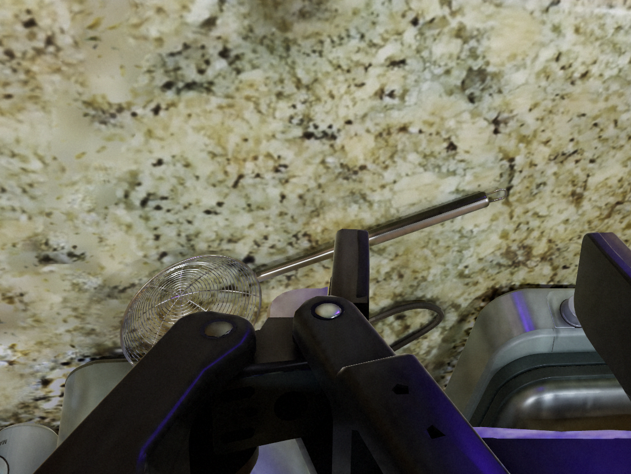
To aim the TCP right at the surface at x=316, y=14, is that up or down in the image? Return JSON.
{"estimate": "up"}

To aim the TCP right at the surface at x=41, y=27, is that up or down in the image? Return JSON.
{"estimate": "up"}

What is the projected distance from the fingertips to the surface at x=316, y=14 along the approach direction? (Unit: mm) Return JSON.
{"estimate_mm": 391}

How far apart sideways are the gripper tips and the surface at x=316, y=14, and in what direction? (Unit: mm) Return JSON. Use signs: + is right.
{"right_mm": -55}

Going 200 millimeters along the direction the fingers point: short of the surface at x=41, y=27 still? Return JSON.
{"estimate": true}

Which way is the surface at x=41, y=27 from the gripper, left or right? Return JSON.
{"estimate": "left"}

